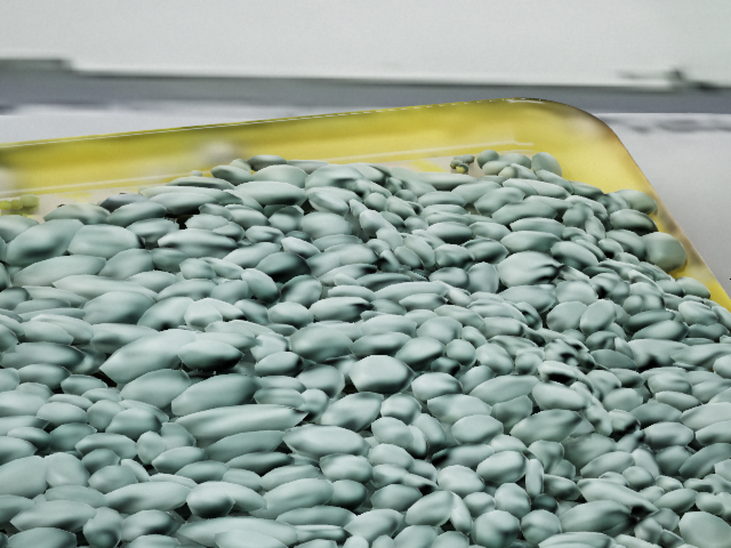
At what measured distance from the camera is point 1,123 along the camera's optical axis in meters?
0.826

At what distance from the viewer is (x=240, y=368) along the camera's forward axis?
69.4 centimetres

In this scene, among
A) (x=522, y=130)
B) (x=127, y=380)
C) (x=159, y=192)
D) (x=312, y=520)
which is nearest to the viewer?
(x=312, y=520)

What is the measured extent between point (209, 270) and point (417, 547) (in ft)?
0.371

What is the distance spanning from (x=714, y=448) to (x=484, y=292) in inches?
3.10

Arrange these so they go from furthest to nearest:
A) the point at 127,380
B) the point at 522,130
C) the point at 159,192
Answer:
1. the point at 522,130
2. the point at 159,192
3. the point at 127,380

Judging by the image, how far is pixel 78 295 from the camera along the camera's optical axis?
73.1 centimetres

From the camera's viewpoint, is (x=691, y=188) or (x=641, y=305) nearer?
(x=641, y=305)

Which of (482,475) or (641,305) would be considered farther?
(641,305)

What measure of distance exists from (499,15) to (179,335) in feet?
0.812

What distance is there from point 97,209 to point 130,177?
31 millimetres

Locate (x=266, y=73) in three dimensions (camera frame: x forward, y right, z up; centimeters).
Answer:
(86.7, -2.9, 5.9)

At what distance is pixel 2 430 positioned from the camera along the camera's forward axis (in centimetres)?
67.4

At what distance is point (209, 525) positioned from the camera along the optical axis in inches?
25.51

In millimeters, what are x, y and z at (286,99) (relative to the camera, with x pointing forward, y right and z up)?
(855, -23, 50)

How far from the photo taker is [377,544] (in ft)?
2.123

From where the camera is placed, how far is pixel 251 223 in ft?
2.455

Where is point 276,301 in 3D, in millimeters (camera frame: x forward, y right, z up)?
(728, -22, -7)

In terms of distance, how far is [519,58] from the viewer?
35.00 inches

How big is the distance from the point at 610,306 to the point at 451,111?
0.112 meters

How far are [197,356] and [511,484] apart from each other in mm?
81

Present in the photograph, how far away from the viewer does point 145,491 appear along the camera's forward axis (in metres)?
0.656

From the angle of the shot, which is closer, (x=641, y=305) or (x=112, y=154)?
(x=641, y=305)
